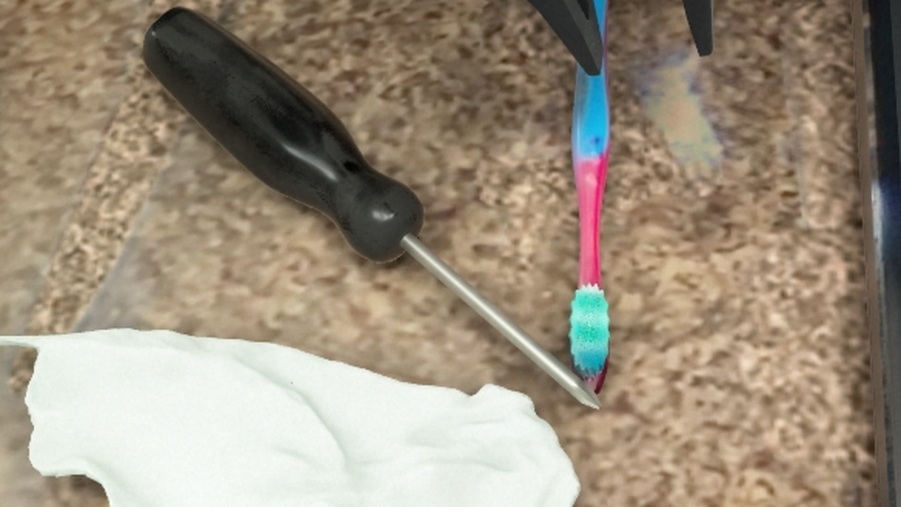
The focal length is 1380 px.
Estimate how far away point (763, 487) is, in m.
0.391
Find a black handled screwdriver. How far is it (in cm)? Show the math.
Position in the image: (231, 94)
Edge pixels: (151, 24), (597, 396)
Span in pixels = √((597 - 151)² + (396 - 24)²) = 581 px
True span ≈ 18.4 cm
Distance = focal length × true span / span in pixels = 1380 × 18.4 / 581 = 43.7 cm
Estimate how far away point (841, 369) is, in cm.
40.3
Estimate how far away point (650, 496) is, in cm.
39.3
